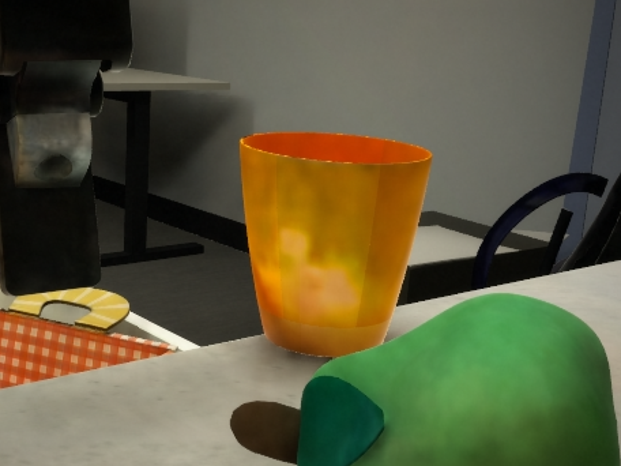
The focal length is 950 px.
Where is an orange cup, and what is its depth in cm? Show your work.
Pixel: (317, 237)
Edges: (249, 244), (412, 244)
Size in the image = 412 − 249 = 163 px
Physical size ≈ 6.5 cm
Distance from the camera = focal length × physical size / size in the image = 950 × 6.5 / 163 = 37.9 cm
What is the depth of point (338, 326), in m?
0.38
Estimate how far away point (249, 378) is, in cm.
35.9
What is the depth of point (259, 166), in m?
0.37
